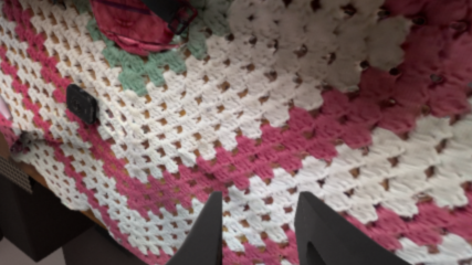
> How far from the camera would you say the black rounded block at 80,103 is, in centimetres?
34.5 centimetres.
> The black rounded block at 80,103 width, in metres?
0.044 metres.
